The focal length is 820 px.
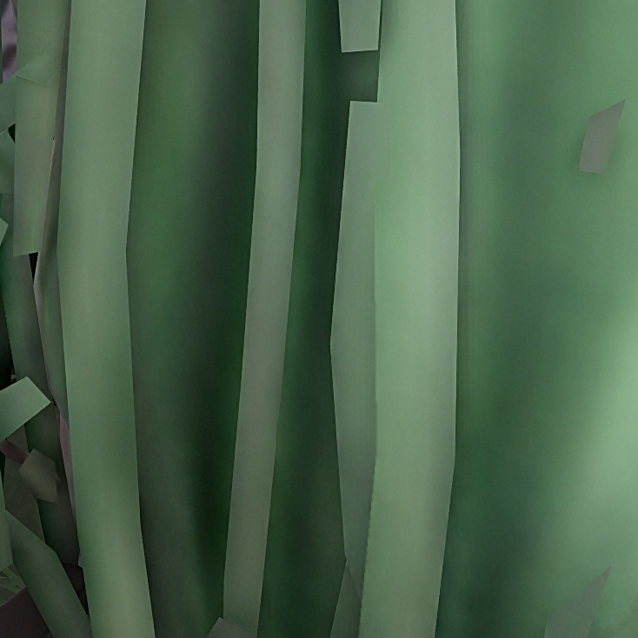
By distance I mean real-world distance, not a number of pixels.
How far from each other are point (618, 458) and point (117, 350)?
0.034 meters

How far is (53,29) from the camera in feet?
0.221

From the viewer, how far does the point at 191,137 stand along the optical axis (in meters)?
0.062

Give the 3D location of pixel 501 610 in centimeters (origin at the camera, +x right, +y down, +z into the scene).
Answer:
(1.2, 1.9, 5.3)

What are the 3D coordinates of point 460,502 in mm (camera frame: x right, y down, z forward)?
(9, 12, 51)

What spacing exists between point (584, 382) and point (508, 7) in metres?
0.022

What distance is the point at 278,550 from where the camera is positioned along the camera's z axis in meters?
0.059

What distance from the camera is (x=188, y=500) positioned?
0.064 m

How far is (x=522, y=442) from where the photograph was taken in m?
0.049

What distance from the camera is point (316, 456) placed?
0.183 ft

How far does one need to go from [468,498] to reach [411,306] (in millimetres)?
13

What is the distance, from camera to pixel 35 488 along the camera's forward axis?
8.8 cm

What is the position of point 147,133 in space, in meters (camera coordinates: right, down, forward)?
(-0.013, -0.014, 0.065)

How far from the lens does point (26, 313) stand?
88mm

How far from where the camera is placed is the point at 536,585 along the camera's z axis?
5.2 cm

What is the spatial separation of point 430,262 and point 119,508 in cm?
3.0

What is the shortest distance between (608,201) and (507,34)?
1.1 centimetres
